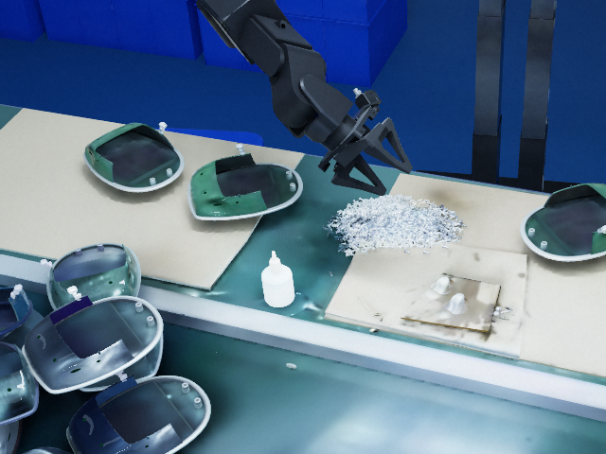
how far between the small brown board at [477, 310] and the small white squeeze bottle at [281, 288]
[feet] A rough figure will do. 1 foot.
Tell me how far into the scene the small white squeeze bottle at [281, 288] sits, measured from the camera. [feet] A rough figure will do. 5 feet.
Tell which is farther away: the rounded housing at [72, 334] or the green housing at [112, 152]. The green housing.
